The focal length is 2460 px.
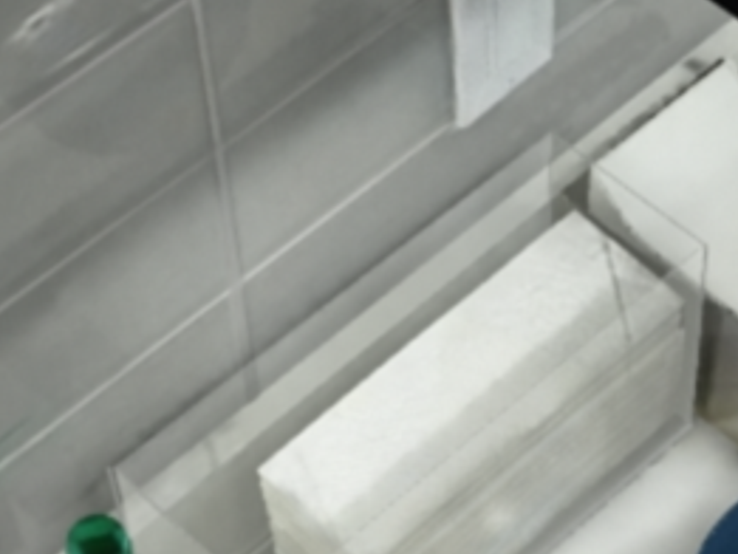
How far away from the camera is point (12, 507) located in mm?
1189

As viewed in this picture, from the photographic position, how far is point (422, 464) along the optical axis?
4.102 ft

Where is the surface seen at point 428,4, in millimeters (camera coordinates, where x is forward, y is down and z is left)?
(1196, -133, -29)

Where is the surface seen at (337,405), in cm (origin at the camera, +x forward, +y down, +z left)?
(127.3, 6.7, 1.6)

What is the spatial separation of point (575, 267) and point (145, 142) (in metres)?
0.316

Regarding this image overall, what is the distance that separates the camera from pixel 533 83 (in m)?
1.318

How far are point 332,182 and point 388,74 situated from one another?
0.205 ft

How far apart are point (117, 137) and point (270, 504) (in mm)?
274

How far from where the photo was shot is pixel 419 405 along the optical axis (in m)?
1.272

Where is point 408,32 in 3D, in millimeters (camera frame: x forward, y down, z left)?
(1198, -119, -19)

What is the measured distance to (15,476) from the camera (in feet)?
3.856

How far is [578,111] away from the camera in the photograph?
1.375 m

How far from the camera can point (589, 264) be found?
1.325m

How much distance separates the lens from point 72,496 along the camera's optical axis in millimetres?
1223

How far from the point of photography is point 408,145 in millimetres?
1261
